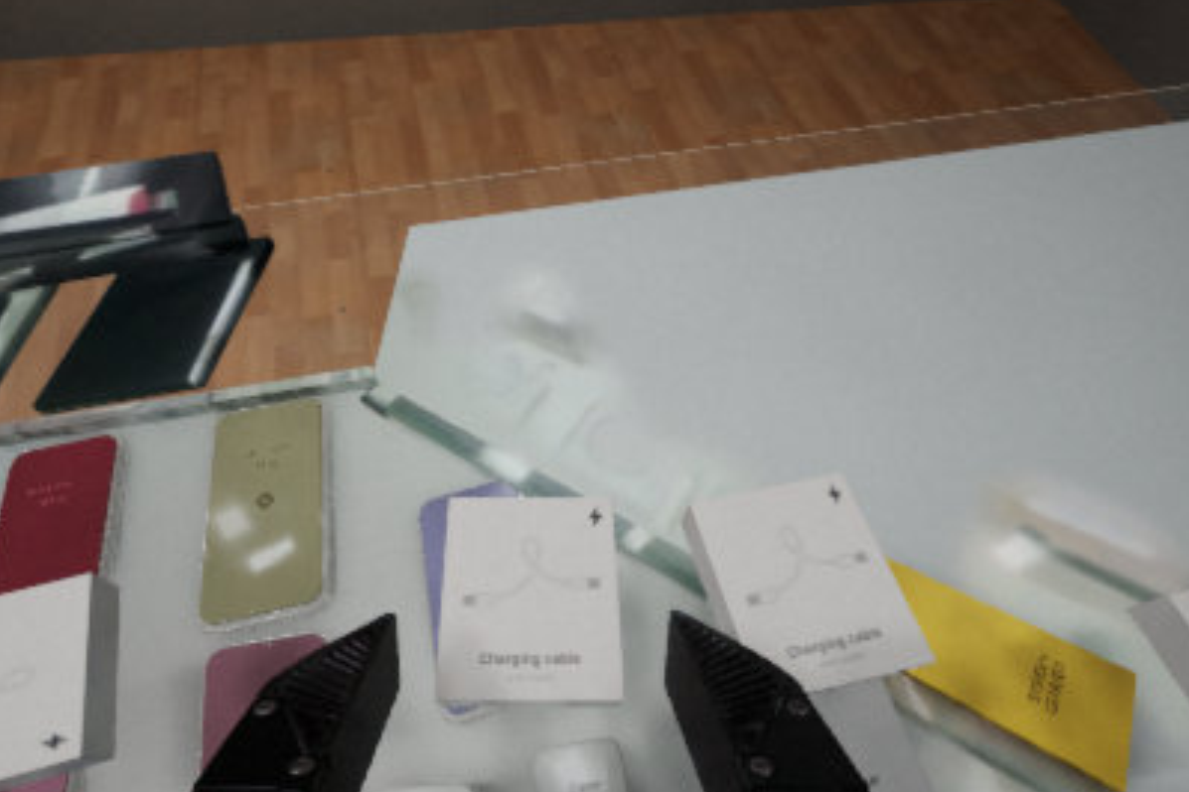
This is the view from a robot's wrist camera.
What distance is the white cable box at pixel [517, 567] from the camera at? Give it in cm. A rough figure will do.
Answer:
It's 24 cm away.
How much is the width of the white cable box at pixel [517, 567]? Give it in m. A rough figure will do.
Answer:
It measures about 0.07 m.
